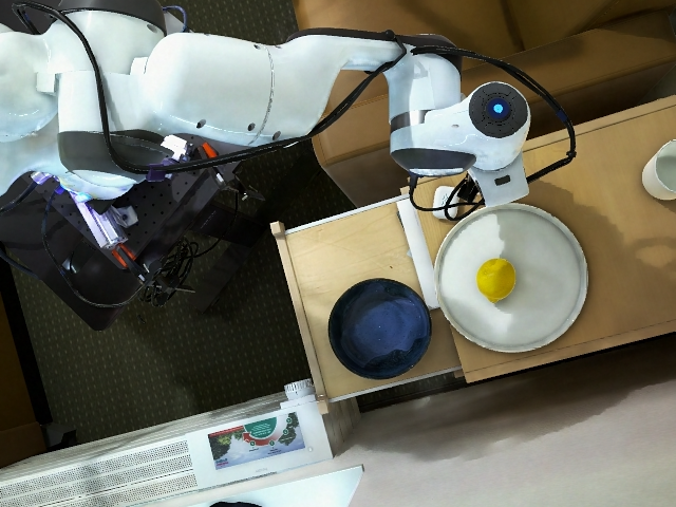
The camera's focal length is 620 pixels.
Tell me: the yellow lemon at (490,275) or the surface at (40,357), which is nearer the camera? The yellow lemon at (490,275).
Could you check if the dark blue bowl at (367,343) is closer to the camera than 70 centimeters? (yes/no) No.
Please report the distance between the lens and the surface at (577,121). 142.2 centimeters.
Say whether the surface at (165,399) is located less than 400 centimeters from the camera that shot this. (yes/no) Yes.
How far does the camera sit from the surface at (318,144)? 123.9 centimeters.
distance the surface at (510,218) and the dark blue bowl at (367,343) 35.3 centimeters.
